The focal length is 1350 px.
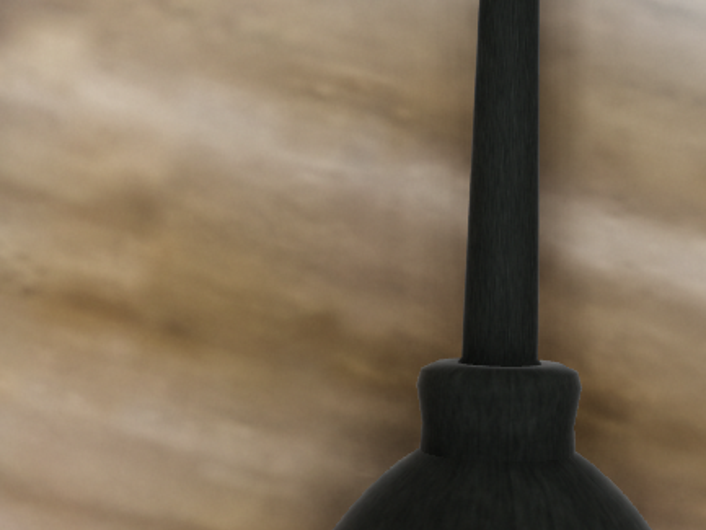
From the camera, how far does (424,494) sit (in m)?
0.140

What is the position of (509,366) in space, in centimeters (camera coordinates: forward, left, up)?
(14.5, -1.7, -1.1)

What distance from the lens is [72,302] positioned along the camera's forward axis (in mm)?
178

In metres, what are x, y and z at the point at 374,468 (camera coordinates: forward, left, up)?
(0.176, -0.003, -0.027)

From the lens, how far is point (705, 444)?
17.0cm

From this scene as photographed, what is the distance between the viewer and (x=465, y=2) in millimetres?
168

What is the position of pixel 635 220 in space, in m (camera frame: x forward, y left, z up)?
(0.168, -0.036, 0.006)

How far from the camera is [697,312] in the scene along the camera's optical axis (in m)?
0.169

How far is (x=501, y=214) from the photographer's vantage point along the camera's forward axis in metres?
0.146

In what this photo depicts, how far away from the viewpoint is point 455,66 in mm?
169

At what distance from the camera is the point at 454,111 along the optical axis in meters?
0.170

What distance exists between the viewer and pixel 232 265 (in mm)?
175
